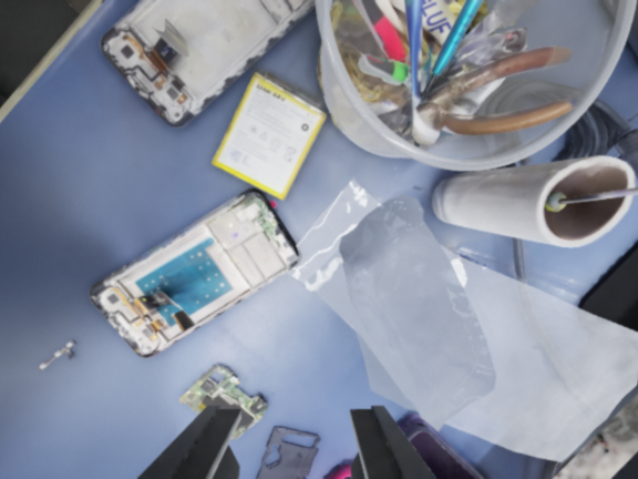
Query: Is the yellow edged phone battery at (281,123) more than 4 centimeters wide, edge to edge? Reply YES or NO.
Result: YES
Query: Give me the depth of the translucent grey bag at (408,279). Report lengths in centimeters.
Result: approx. 21.3 centimeters
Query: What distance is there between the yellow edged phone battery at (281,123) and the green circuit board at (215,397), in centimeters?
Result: approx. 23.1 centimeters
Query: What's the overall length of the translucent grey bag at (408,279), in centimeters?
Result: approx. 17.9 centimeters
